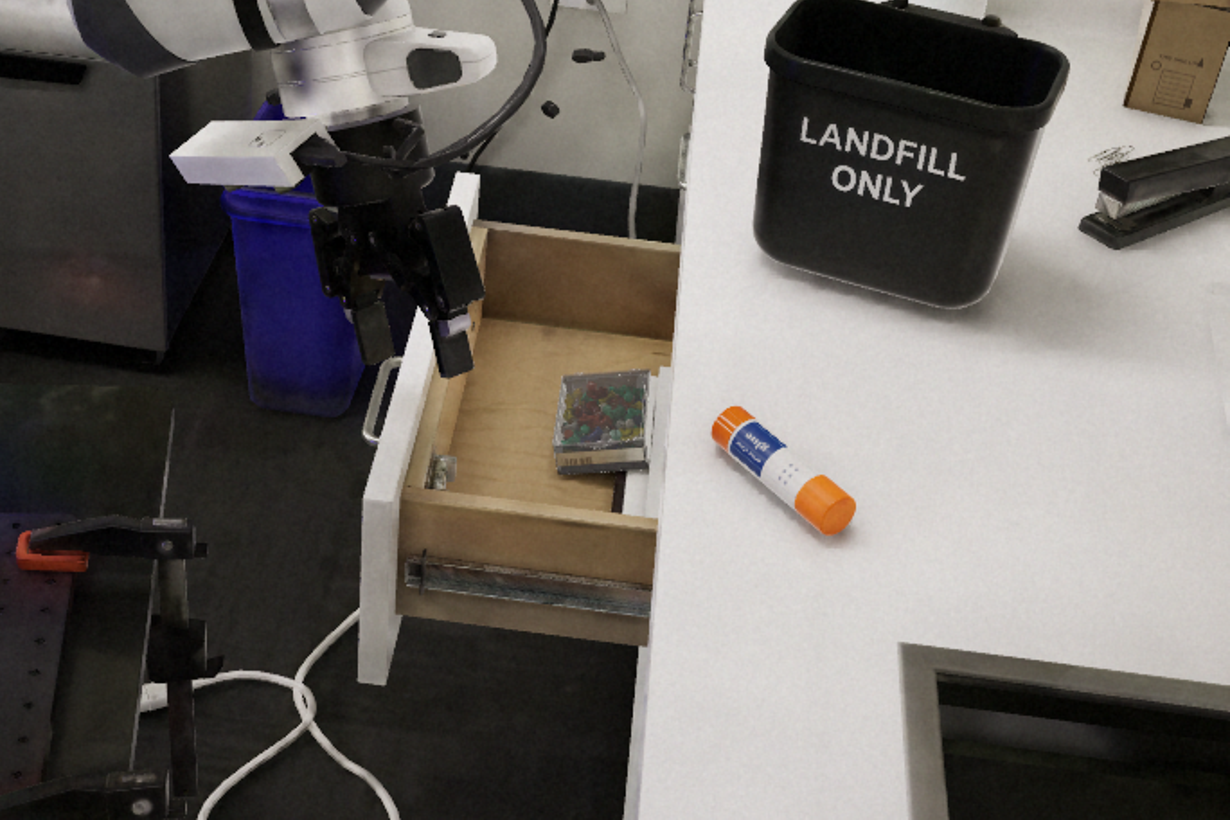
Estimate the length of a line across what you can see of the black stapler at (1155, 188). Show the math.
Physical span: about 5.9 cm
Edge pixels: (1147, 156), (1166, 231)
Span in pixels = sqrt((1166 - 1147)^2 + (231 - 156)^2) = 77 px
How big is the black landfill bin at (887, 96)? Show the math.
Physical span: about 20.1 cm
Edge pixels: (856, 285), (930, 7)
Span in pixels = sqrt((930 - 856)^2 + (285 - 7)^2) = 288 px
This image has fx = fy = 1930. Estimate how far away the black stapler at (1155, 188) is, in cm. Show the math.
Depth = focal length * physical span / span in pixels = 1930 * 5.9 / 77 = 147.9 cm
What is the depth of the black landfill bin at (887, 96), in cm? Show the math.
Depth = focal length * physical span / span in pixels = 1930 * 20.1 / 288 = 134.7 cm
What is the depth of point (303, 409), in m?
2.616
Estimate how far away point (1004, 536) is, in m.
1.128
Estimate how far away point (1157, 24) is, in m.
1.575
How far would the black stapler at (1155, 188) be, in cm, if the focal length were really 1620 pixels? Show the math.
Depth = focal length * physical span / span in pixels = 1620 * 5.9 / 77 = 124.1 cm
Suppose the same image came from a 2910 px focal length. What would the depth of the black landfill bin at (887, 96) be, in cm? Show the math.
Depth = focal length * physical span / span in pixels = 2910 * 20.1 / 288 = 203.1 cm
